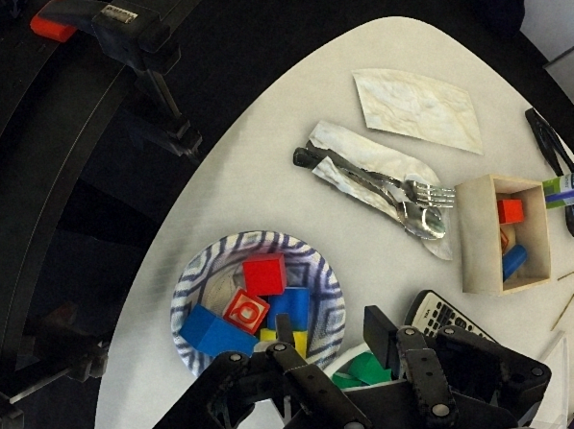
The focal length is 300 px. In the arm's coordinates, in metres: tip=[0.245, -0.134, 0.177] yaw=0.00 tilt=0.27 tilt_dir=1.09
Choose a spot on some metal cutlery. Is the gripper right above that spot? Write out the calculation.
Metal cutlery: pixel (431, 223)
Going straight down, the gripper lands at: (293, 304)
Offset right in the picture: about 0.166 m
Offset up in the picture: about 0.067 m
Picture right, in the arm's axes = (cos(yaw), sin(yaw)) = (cos(0.00), sin(0.00)) = (1.000, 0.000)
Picture up, in the arm's axes = (-sin(yaw), cos(yaw)) = (0.000, 1.000)
Move = offset right * picture right + offset up * picture up = 0.166 * (1.000, 0.000) + 0.067 * (0.000, 1.000) = (0.166, 0.067) m
New position = tip + move = (0.245, -0.134) + (0.166, 0.067) = (0.411, -0.067) m
Distance to move = sqrt(0.166^2 + 0.067^2) = 0.179 m
Lined up (within 0.02 m)? 0.179 >= 0.02, so no
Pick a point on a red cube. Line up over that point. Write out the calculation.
Red cube: pixel (270, 274)
Going straight down, the gripper lands at: (293, 304)
Offset right in the picture: about -0.020 m
Offset up in the picture: about 0.028 m
Picture right, in the arm's axes = (cos(yaw), sin(yaw)) = (cos(0.00), sin(0.00)) = (1.000, 0.000)
Picture up, in the arm's axes = (-sin(yaw), cos(yaw)) = (0.000, 1.000)
Move = offset right * picture right + offset up * picture up = -0.020 * (1.000, 0.000) + 0.028 * (0.000, 1.000) = (-0.020, 0.028) m
New position = tip + move = (0.245, -0.134) + (-0.020, 0.028) = (0.225, -0.106) m
Distance to move = sqrt((-0.020)^2 + 0.028^2) = 0.034 m
Lined up before moving (within 0.02 m)? 0.034 >= 0.02, so no
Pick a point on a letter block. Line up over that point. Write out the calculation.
Letter block: pixel (247, 309)
Going straight down, the gripper lands at: (293, 304)
Offset right in the picture: about -0.039 m
Offset up in the picture: about -0.002 m
Picture right, in the arm's axes = (cos(yaw), sin(yaw)) = (cos(0.00), sin(0.00)) = (1.000, 0.000)
Picture up, in the arm's axes = (-sin(yaw), cos(yaw)) = (0.000, 1.000)
Move = offset right * picture right + offset up * picture up = -0.039 * (1.000, 0.000) + (-0.002) * (0.000, 1.000) = (-0.039, -0.002) m
New position = tip + move = (0.245, -0.134) + (-0.039, -0.002) = (0.206, -0.136) m
Distance to move = sqrt((-0.039)^2 + (-0.002)^2) = 0.039 m
Lined up before moving (within 0.02 m)? 0.039 >= 0.02, so no
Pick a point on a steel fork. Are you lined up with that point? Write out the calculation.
Steel fork: pixel (412, 191)
Going straight down, the gripper lands at: (293, 304)
Offset right in the picture: about 0.152 m
Offset up in the picture: about 0.105 m
Picture right, in the arm's axes = (cos(yaw), sin(yaw)) = (cos(0.00), sin(0.00)) = (1.000, 0.000)
Picture up, in the arm's axes = (-sin(yaw), cos(yaw)) = (0.000, 1.000)
Move = offset right * picture right + offset up * picture up = 0.152 * (1.000, 0.000) + 0.105 * (0.000, 1.000) = (0.152, 0.105) m
New position = tip + move = (0.245, -0.134) + (0.152, 0.105) = (0.397, -0.029) m
Distance to move = sqrt(0.152^2 + 0.105^2) = 0.185 m
Lined up (within 0.02 m)? 0.185 >= 0.02, so no
